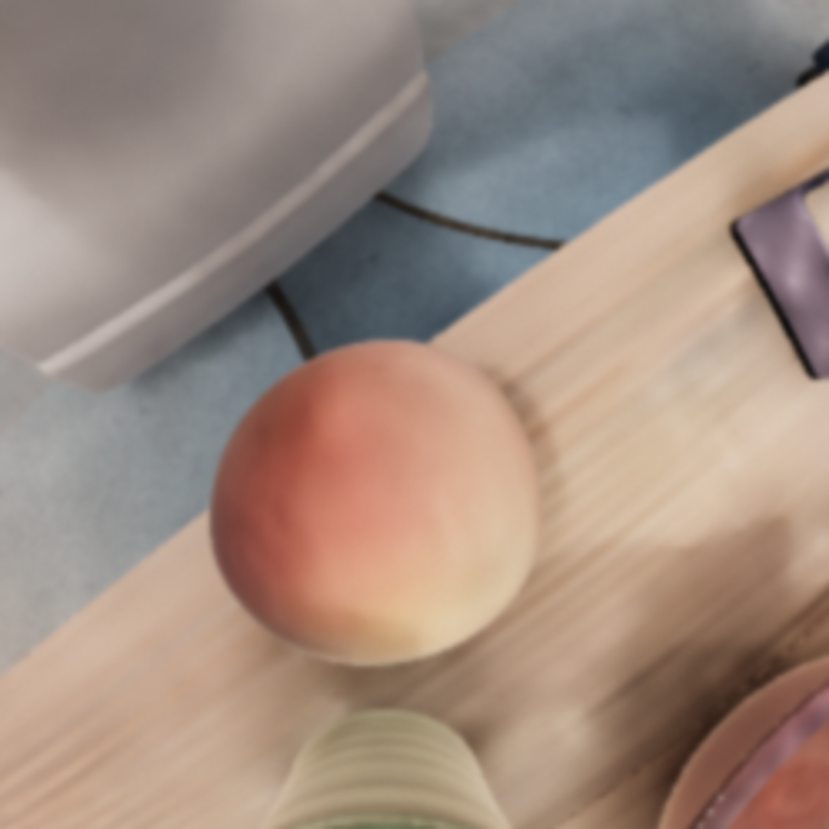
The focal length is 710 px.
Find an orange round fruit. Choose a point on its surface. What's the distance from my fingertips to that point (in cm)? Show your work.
Where the fingertips would meet: pixel (356, 654), depth ≈ 10.4 cm
Orange round fruit: pixel (337, 494), depth ≈ 12.7 cm
Forward = object depth - fingertip depth = 12.7 - 10.4 = 2.3 cm
Right of the fingertips ≈ -0.4 cm
Down from the fingertips ≈ -2.4 cm
Straight-line distance = sqrt(forward^2 + right^2 + down^2) = sqrt(2.3^2 + (-0.4)^2 + (-2.4)^2) = 3.3 cm
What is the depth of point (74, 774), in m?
0.208
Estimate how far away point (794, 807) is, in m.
0.204
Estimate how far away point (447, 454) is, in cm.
12.9
